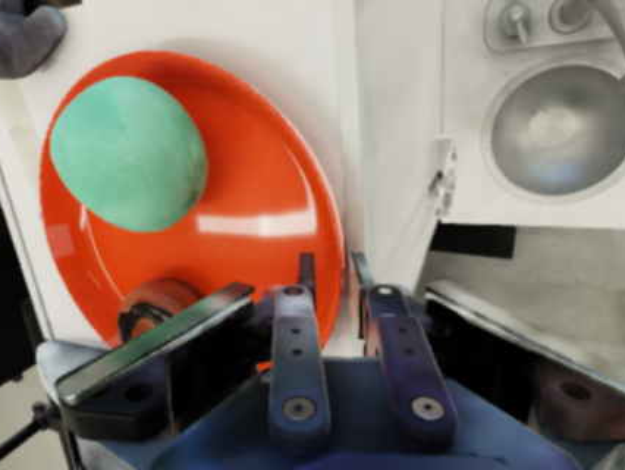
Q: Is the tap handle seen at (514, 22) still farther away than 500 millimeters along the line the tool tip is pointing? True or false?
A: false
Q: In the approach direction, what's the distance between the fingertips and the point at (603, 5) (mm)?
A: roughly 173 millimeters
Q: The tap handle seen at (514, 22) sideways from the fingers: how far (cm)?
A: right by 19 centimeters
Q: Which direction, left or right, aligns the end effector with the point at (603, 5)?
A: right
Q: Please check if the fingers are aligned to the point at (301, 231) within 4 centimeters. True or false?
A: true
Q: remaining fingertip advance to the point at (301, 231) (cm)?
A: roughly 2 centimeters
